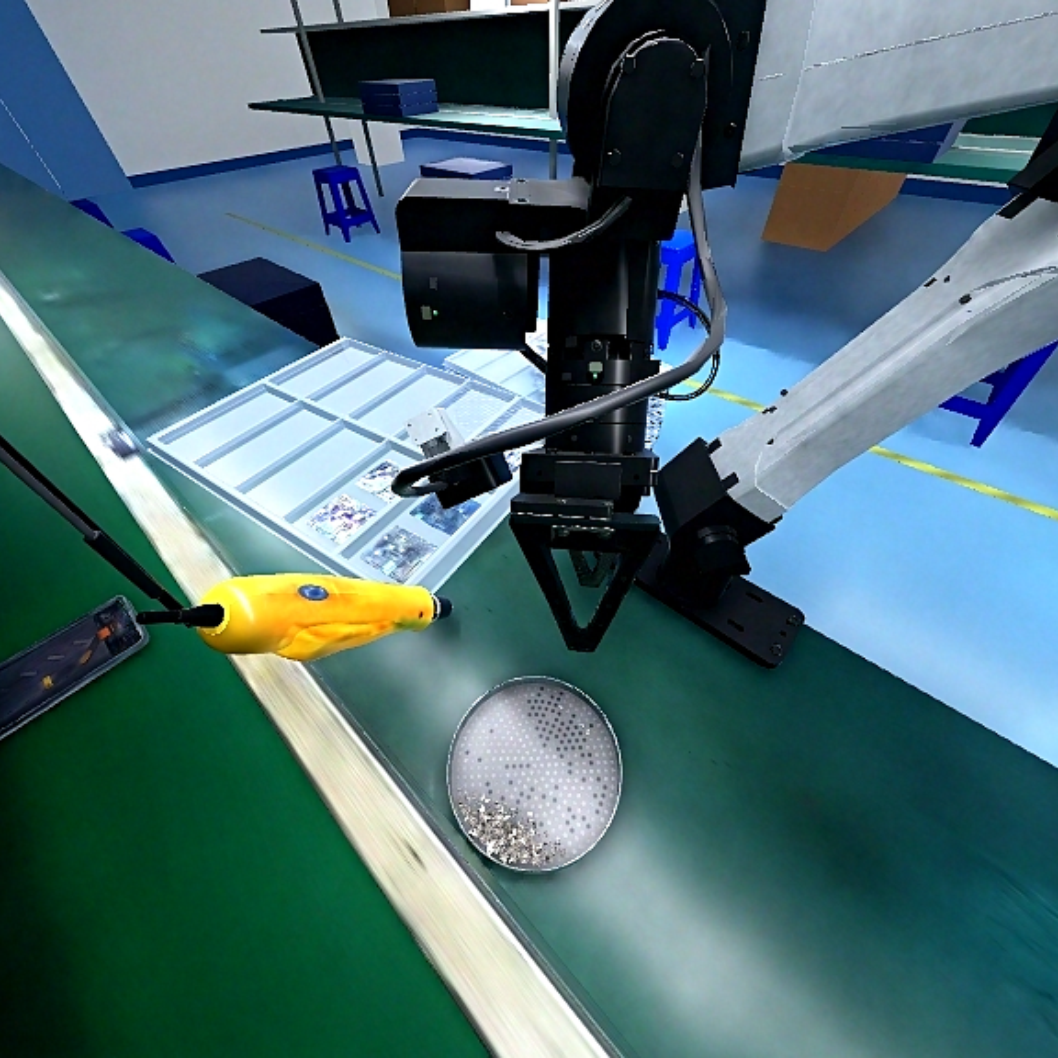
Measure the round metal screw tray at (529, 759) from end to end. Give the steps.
True size ~ 13.2 cm
Edge pixels: (446, 775), (622, 775)
Apparent size = 622 - 446 = 176 px
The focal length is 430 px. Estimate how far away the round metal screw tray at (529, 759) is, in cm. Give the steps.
Depth = focal length * true size / apparent size = 430 * 13.2 / 176 = 32.2 cm
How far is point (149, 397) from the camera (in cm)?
72.0
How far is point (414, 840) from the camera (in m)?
0.305
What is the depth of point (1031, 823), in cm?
30.5
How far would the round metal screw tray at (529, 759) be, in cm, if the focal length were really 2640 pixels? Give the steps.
Depth = focal length * true size / apparent size = 2640 * 13.2 / 176 = 198.0 cm
